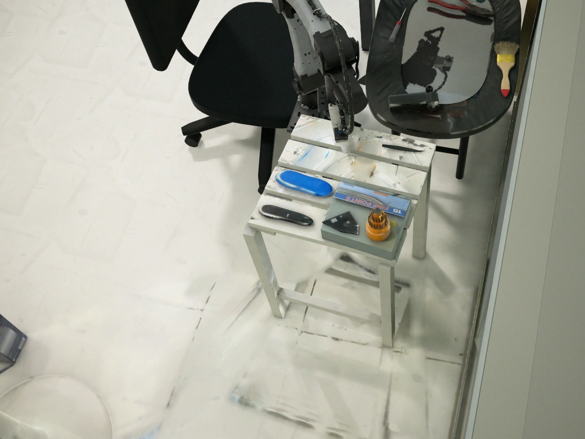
is point [295, 21] further away than 3 m from cam
A. No
B. Yes
A
How much distance separates the camera from the red handled pliers at [474, 9]?
A. 20.19 m
B. 9.51 m
C. 4.48 m
D. 2.11 m
D
Find the depth of point [396, 2].
A. 0.98 m
B. 0.65 m
C. 1.46 m
D. 2.18 m
D
Which is closer to the camera if you compare point [498, 291] and point [466, 409]?
A. point [498, 291]
B. point [466, 409]
A
